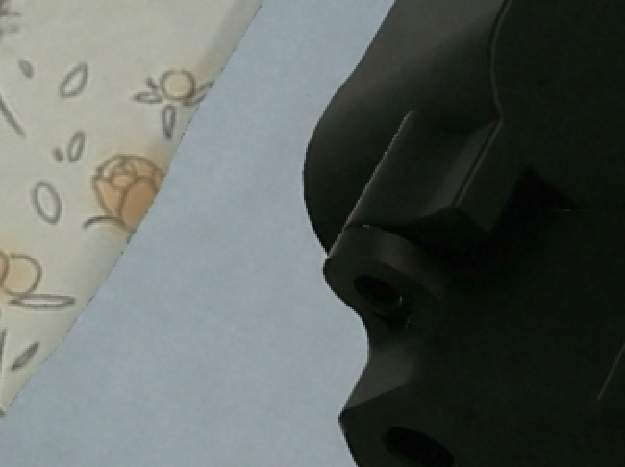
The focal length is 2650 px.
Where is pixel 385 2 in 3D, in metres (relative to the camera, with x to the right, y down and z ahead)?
(0.017, -0.054, 0.621)

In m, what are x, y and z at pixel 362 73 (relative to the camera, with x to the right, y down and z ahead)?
(0.004, -0.013, 0.225)

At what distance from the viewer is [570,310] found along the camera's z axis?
0.628 feet

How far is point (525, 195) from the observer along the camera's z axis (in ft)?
0.660

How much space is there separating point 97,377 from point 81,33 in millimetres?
86

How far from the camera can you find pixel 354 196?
0.713 ft

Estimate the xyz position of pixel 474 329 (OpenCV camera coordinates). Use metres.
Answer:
(0.012, 0.007, 0.195)

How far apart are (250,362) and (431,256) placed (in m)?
0.379

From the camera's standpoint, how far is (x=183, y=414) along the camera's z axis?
57.0cm

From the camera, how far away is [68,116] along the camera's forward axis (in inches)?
23.50

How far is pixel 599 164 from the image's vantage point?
0.201 metres

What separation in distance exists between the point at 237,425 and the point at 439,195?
37.7 cm

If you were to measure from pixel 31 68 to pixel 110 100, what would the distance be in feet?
0.063

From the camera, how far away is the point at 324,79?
0.609 metres

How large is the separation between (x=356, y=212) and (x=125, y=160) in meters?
0.394

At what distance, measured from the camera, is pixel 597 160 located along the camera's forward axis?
7.93 inches

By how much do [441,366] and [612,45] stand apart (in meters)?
0.030

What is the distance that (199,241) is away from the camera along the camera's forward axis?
0.585 metres
